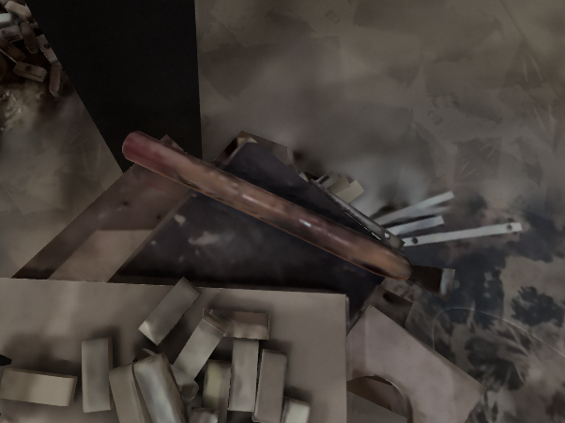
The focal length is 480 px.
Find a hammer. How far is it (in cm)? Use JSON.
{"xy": [193, 168], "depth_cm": 47.5}
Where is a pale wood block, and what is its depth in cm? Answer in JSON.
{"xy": [60, 394], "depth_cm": 41.4}
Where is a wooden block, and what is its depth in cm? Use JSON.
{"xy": [194, 359], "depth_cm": 42.1}
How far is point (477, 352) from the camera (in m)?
0.924
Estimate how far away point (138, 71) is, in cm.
53.0
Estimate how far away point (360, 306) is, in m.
0.484
